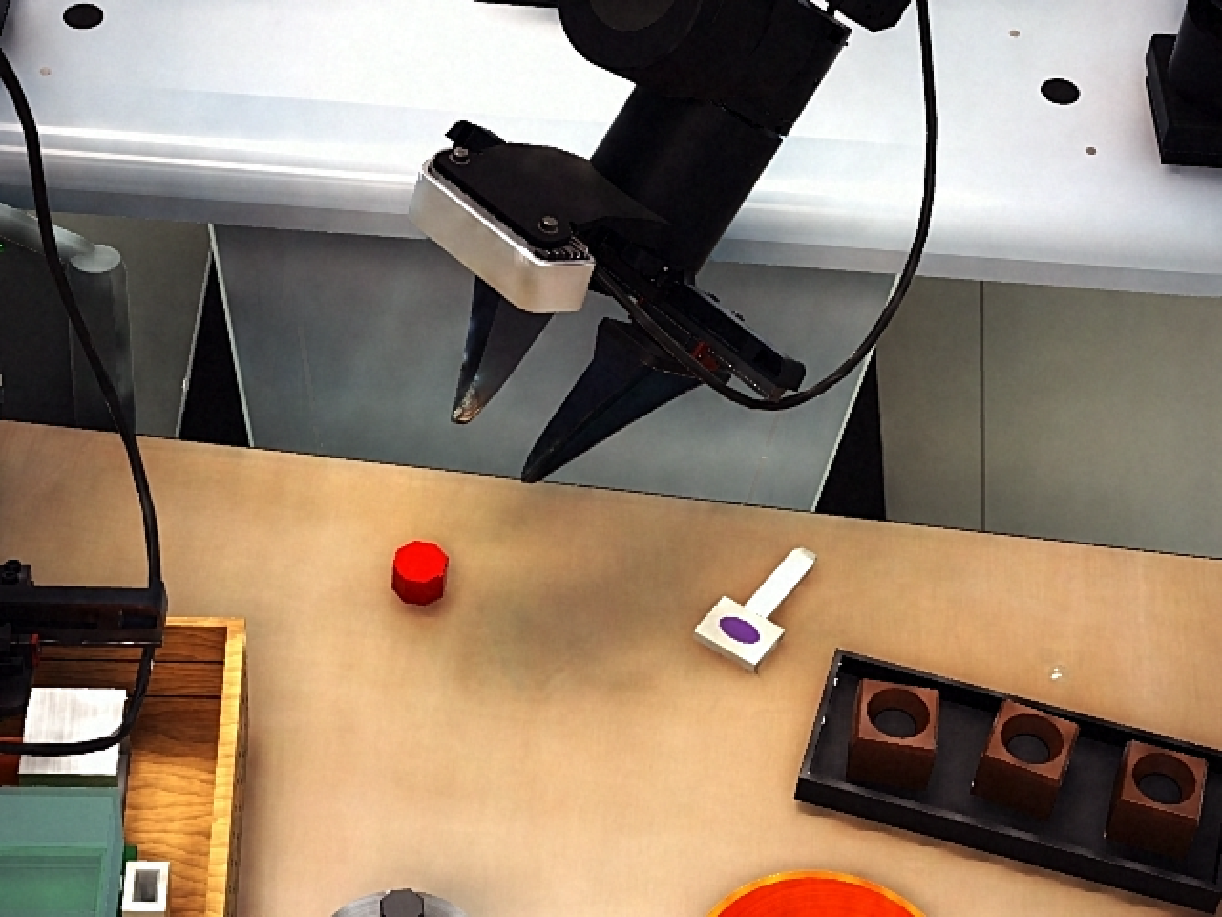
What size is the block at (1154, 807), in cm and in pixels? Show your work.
Real size ≈ 3.7 cm
Edge pixels: (1143, 849), (1170, 751)
Apparent size = √((1170 − 1143)² + (849 − 751)²) = 102 px
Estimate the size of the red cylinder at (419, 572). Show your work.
Real size ≈ 2.4 cm
Edge pixels: (416, 603), (423, 542)
Apparent size = √((423 − 416)² + (603 − 542)²) = 61 px
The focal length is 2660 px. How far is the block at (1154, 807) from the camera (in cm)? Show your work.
Distance from the camera = focal length × real size / apparent size = 2660 × 3.7 / 102 = 96.5 cm
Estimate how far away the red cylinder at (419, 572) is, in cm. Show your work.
Distance from the camera = focal length × real size / apparent size = 2660 × 2.4 / 61 = 104.7 cm
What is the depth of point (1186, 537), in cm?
210.6
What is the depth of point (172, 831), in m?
0.938
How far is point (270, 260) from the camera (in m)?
1.445
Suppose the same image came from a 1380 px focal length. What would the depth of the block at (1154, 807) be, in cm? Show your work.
Distance from the camera = focal length × real size / apparent size = 1380 × 3.7 / 102 = 50.1 cm
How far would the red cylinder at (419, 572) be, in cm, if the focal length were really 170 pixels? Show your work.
Distance from the camera = focal length × real size / apparent size = 170 × 2.4 / 61 = 6.7 cm
